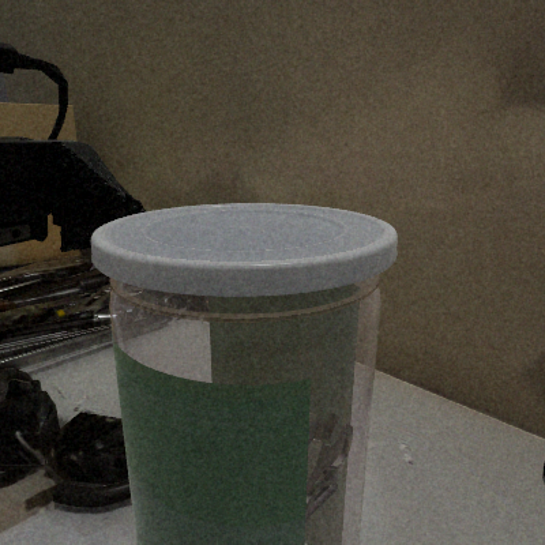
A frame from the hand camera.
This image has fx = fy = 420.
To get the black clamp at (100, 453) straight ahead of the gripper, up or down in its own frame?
It's down in the gripper's frame.
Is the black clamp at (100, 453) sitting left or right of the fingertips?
Pretty sure it's left.
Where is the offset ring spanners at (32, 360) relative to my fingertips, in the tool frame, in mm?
The gripper should go 208 millimeters left, 40 millimeters down and 329 millimeters forward.
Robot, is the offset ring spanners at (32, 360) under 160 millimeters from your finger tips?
No
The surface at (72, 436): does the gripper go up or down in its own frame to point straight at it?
In the gripper's own frame, the vertical direction toward the surface at (72, 436) is down.
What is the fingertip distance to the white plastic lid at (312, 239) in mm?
I'd put it at 68 millimeters.
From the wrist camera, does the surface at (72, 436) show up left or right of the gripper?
left
